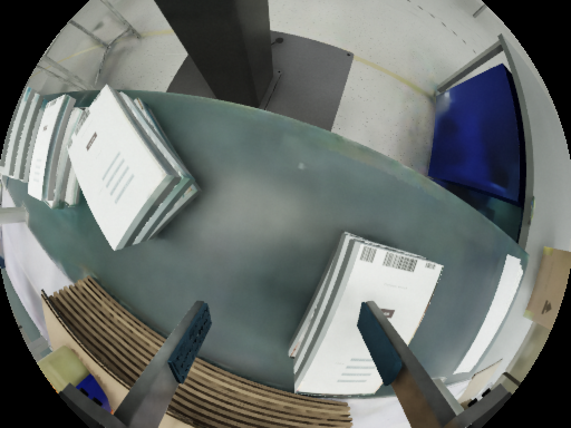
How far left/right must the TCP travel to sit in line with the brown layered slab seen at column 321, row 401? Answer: 5.4 cm to the right.
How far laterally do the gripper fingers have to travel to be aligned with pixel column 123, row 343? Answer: It comes to 19.7 cm to the left.
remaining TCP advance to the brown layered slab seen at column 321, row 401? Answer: 5.6 cm forward.
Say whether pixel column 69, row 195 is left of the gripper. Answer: Yes.
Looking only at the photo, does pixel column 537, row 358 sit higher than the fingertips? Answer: No.
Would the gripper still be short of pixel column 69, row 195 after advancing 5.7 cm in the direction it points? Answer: Yes.
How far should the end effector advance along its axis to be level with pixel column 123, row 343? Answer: Pixel column 123, row 343 is 2.3 cm ahead.
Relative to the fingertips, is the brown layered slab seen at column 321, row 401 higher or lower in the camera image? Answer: The brown layered slab seen at column 321, row 401 is lower in the camera image.
